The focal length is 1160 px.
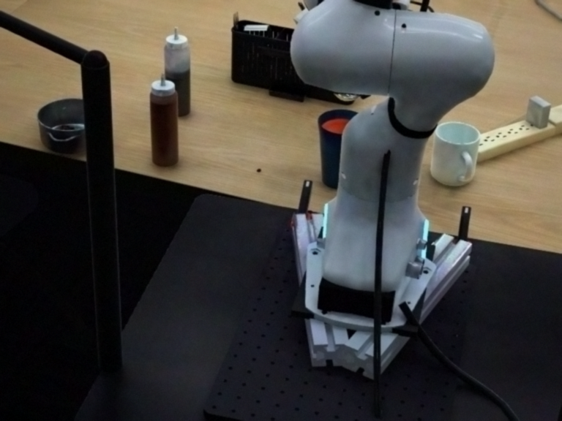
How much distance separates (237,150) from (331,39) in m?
0.698

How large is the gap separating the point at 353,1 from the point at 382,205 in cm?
26.2

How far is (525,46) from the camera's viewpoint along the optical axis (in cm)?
249.5

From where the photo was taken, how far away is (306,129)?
216.9 centimetres

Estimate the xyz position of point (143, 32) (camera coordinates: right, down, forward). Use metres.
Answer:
(-0.295, -0.383, 2.486)

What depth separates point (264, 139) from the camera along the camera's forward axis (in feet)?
7.003

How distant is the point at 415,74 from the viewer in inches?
56.04

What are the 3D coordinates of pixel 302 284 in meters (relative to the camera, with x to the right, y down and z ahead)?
(0.030, 0.103, 1.601)

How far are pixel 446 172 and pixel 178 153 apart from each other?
470mm

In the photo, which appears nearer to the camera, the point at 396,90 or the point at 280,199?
the point at 396,90

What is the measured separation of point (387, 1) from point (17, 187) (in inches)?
51.05

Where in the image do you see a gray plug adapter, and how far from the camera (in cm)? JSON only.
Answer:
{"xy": [535, 108], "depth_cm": 214.6}

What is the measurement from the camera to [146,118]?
2.181 meters

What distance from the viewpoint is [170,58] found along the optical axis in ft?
6.951

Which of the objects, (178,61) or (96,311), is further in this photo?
(178,61)

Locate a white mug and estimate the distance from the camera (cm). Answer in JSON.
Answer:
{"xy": [459, 156], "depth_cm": 198.0}

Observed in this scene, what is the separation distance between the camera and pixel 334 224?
1.570 m

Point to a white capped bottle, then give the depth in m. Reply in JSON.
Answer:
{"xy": [168, 113], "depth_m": 1.979}

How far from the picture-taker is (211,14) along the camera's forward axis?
257.4 centimetres

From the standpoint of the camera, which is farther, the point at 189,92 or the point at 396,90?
the point at 189,92
